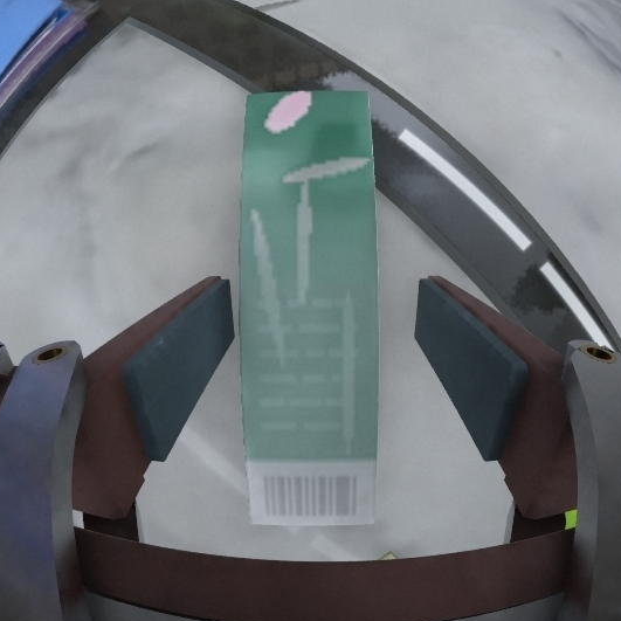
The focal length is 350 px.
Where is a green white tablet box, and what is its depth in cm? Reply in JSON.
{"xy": [315, 294], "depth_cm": 9.1}
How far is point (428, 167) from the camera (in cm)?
14.2
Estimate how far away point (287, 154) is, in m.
0.09
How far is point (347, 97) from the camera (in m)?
0.09
